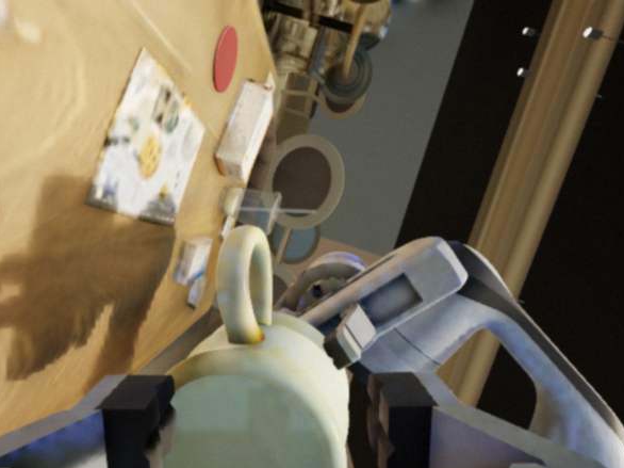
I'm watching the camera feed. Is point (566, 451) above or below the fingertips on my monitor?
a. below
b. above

a.

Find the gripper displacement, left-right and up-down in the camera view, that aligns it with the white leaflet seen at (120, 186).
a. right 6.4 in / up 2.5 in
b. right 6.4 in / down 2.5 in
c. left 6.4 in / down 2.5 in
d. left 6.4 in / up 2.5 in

d.

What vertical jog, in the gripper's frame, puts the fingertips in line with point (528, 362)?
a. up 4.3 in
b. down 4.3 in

b.

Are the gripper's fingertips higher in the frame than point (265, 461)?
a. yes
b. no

a.

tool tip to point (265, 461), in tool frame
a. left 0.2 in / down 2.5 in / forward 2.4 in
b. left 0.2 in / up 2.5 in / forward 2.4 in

a.

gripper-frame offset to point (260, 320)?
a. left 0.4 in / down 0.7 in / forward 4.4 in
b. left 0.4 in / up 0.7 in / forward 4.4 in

a.

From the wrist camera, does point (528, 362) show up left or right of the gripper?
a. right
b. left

a.

